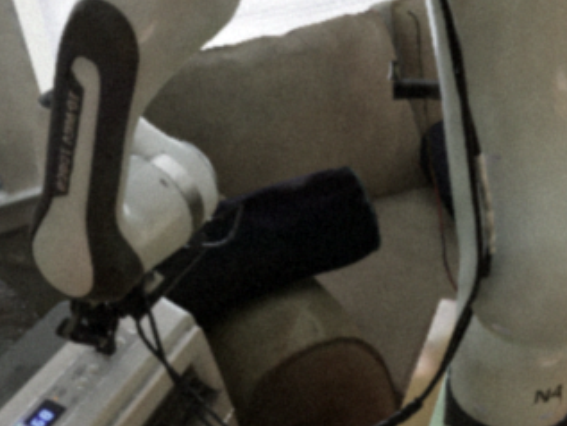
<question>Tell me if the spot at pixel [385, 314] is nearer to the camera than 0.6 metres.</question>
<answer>no</answer>
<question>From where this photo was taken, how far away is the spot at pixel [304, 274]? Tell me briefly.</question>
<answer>The spot at pixel [304, 274] sits 1.156 metres from the camera.</answer>
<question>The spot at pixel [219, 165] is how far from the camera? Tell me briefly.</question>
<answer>The camera is separated from the spot at pixel [219, 165] by 1.550 metres.</answer>
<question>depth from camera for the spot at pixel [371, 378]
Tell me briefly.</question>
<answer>The spot at pixel [371, 378] sits 1.188 metres from the camera.</answer>
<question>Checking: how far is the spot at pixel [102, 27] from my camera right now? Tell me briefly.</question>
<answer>The depth of the spot at pixel [102, 27] is 0.474 metres.</answer>
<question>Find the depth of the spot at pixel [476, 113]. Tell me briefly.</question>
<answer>The depth of the spot at pixel [476, 113] is 0.425 metres.</answer>
